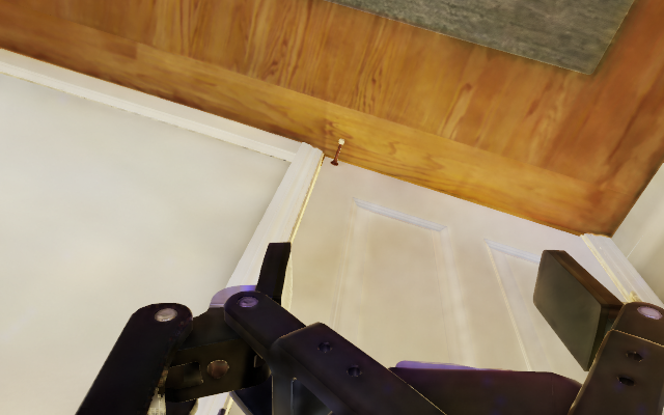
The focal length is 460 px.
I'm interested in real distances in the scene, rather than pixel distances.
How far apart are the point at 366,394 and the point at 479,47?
1.237 meters

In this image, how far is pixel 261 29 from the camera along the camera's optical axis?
121.5 centimetres

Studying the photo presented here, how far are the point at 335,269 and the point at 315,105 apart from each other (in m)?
0.583

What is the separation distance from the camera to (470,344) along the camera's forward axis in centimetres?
79.8

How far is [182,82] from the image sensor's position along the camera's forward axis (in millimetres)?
1307

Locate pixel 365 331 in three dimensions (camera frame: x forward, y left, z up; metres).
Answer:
(0.752, -0.055, -0.203)

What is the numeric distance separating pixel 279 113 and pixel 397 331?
0.768m

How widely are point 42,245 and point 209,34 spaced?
75.0 cm

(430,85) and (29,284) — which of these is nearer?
(29,284)

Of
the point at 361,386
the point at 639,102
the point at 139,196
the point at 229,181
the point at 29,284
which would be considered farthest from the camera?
the point at 639,102

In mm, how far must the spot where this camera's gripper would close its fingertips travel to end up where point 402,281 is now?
751

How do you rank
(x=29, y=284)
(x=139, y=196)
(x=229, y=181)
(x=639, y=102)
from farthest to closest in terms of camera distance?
1. (x=639, y=102)
2. (x=229, y=181)
3. (x=139, y=196)
4. (x=29, y=284)

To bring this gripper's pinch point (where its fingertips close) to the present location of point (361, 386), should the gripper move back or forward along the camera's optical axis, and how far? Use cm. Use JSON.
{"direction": "back", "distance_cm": 9.2}

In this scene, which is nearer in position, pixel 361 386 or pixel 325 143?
pixel 361 386

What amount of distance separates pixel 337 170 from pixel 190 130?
411 millimetres

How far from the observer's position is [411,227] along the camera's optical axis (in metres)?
1.110

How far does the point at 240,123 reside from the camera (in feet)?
4.382

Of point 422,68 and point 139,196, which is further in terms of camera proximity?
point 422,68

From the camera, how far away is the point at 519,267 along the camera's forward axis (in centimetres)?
109.3

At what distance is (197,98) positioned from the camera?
132.3 centimetres

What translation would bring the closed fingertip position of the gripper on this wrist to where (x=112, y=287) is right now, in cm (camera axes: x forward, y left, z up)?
(51.0, 35.4, -10.0)

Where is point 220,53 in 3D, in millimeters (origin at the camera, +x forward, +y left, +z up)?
(1257, 306, 422)

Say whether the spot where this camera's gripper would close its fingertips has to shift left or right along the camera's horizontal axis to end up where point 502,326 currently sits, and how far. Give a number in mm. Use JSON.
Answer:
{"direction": "right", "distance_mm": 295}

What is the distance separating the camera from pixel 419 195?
1292 mm

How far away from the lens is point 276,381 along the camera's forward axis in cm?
9.5

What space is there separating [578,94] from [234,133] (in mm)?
917

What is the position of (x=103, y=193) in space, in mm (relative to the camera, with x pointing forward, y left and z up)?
(878, 438, 27)
